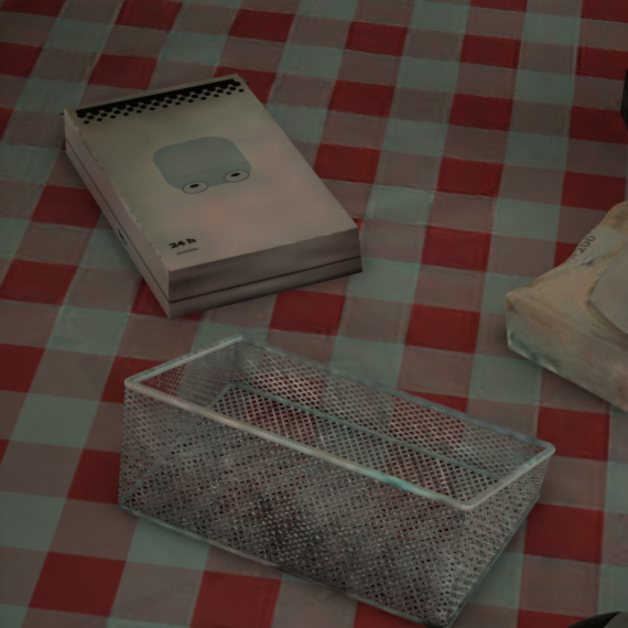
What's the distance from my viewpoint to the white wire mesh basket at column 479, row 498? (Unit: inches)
41.2 inches
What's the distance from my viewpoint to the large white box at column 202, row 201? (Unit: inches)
51.7 inches
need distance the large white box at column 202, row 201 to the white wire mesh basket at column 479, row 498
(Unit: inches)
13.7 inches
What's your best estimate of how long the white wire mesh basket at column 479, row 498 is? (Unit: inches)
8.2 inches
